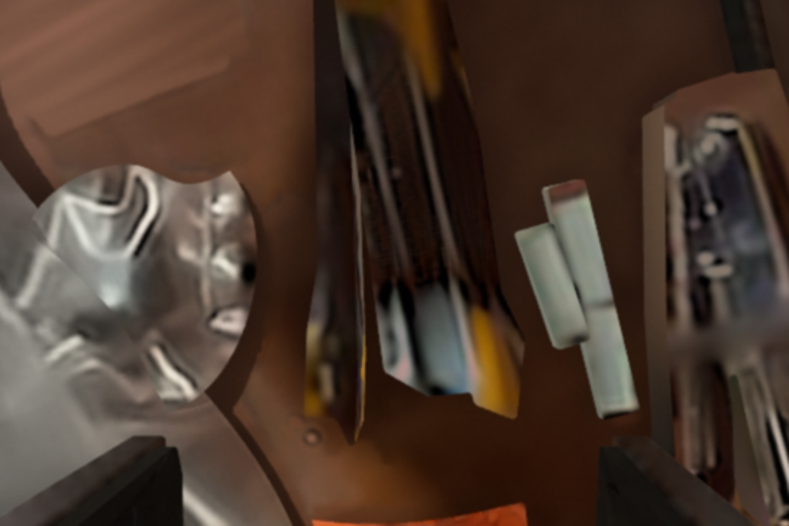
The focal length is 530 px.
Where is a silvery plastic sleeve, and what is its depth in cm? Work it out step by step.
Pixel: (188, 275)
Edge pixels: (103, 166), (238, 342)
Size in pixels = √((238 − 103)² + (342 − 166)²) = 222 px
Physical size ≈ 4.8 cm
Depth = focal length × physical size ÷ size in pixels = 530 × 4.8 ÷ 222 = 11.5 cm
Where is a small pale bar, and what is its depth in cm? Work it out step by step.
Pixel: (598, 303)
Edge pixels: (562, 182), (620, 415)
Size in pixels = √((620 − 562)² + (415 − 182)²) = 240 px
Physical size ≈ 5.6 cm
Depth = focal length × physical size ÷ size in pixels = 530 × 5.6 ÷ 240 = 12.4 cm
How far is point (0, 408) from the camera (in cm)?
9.1
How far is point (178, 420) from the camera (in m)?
0.117
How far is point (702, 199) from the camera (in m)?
0.109
